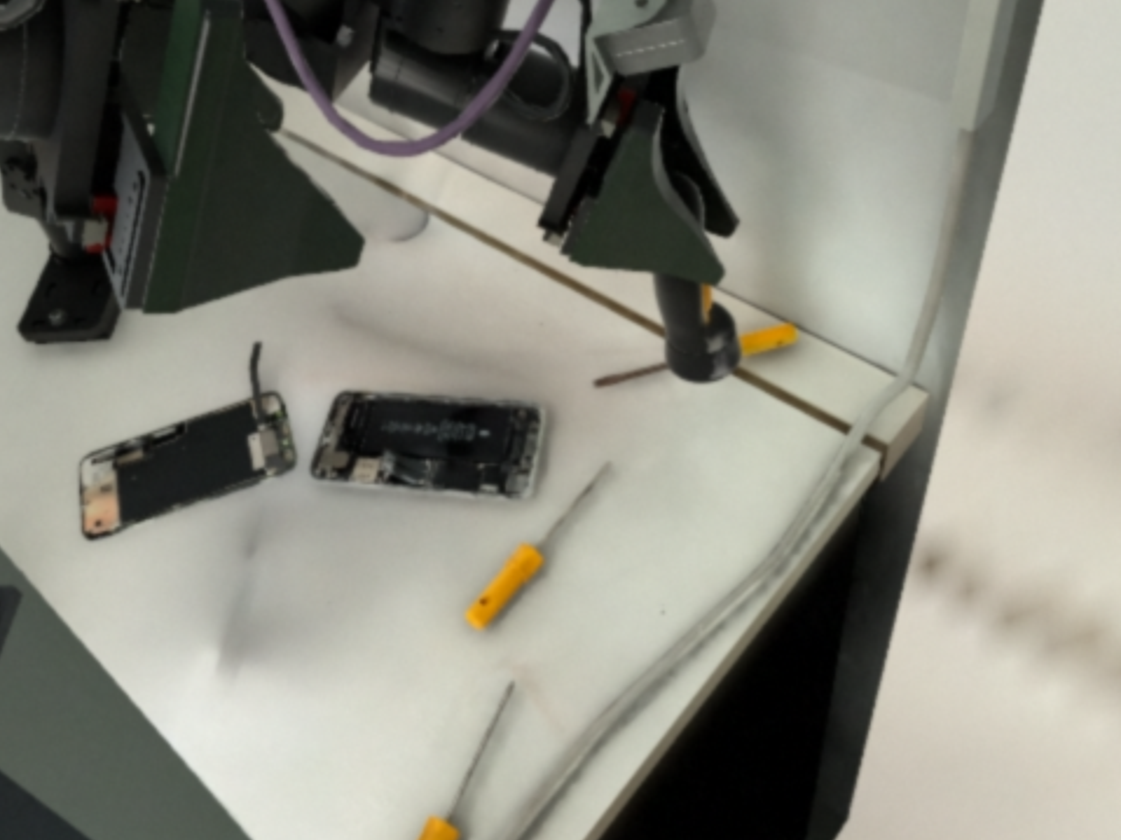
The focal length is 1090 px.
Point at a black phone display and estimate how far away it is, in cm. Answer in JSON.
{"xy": [230, 436], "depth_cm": 75.3}
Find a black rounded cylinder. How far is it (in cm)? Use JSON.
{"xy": [700, 335], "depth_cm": 62.5}
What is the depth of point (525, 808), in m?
0.54
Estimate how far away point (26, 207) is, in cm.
81.4
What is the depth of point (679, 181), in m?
0.57
